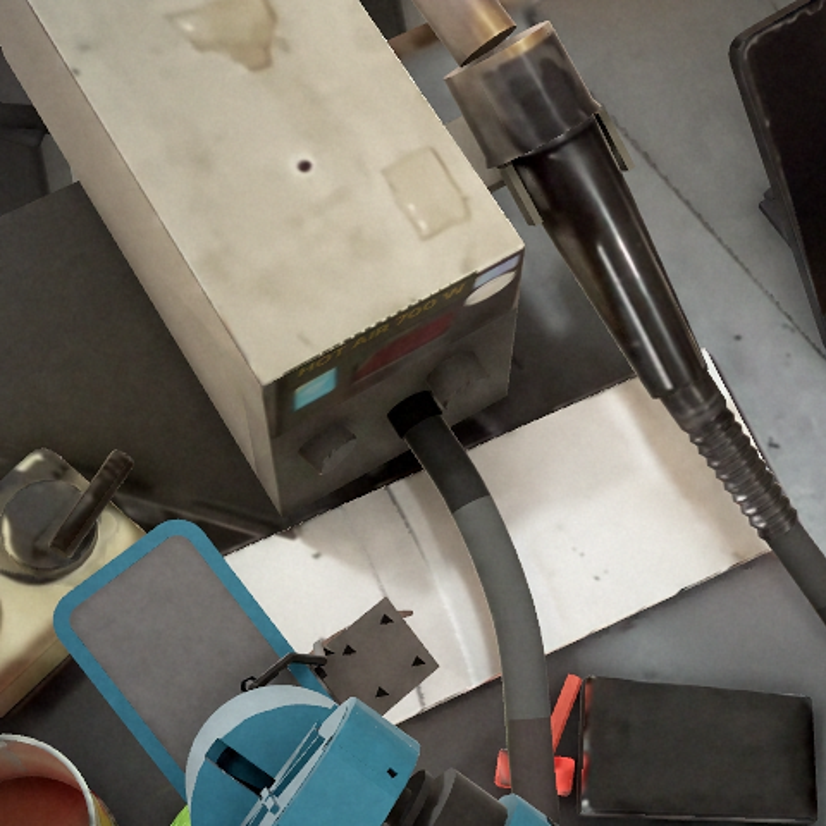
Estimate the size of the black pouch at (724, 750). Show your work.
Actual span ≈ 9.3 cm
Opposite edges: (578, 746), (815, 754)
Apparent span = √((815 − 578)² + (754 − 746)²) = 237 px
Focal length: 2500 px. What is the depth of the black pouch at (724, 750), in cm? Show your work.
Distance = focal length × actual span / apparent span = 2500 × 9.3 / 237 = 98.1 cm
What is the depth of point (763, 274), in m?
1.050
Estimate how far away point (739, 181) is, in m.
1.062
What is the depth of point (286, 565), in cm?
98.3
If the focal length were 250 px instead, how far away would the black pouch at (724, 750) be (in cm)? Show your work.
Distance = focal length × actual span / apparent span = 250 × 9.3 / 237 = 9.8 cm
